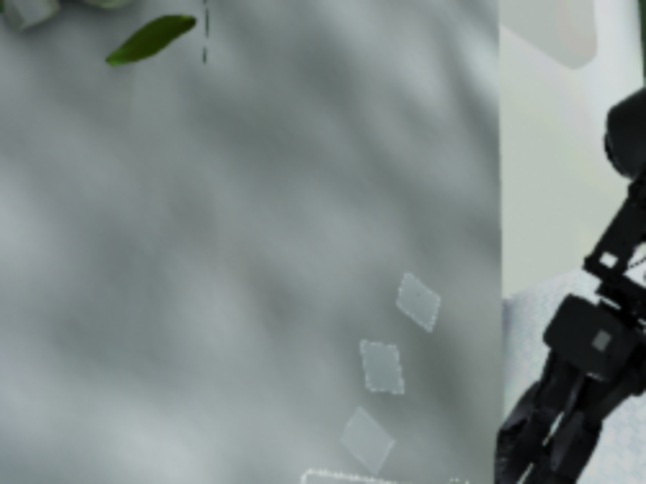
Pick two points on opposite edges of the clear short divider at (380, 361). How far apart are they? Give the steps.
True size: about 5.1 cm
Edge pixels: (378, 342), (385, 390)
Apparent size = sqrt((385 - 378)^2 + (390 - 342)^2) = 49 px
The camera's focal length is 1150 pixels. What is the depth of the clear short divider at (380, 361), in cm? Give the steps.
Depth = focal length * true size / apparent size = 1150 * 5.1 / 49 = 119.7 cm
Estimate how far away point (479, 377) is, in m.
1.24
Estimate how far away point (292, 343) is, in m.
1.08
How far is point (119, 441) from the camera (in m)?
0.92
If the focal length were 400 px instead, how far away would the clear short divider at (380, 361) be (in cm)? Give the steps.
Depth = focal length * true size / apparent size = 400 * 5.1 / 49 = 41.6 cm
